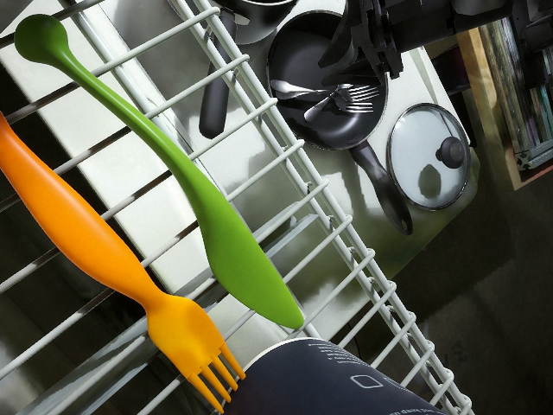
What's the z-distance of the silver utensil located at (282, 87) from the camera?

About 19.5 inches

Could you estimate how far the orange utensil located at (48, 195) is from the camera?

About 5.1 inches

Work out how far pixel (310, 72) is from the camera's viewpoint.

About 21.2 inches

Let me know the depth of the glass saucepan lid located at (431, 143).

About 23.5 inches

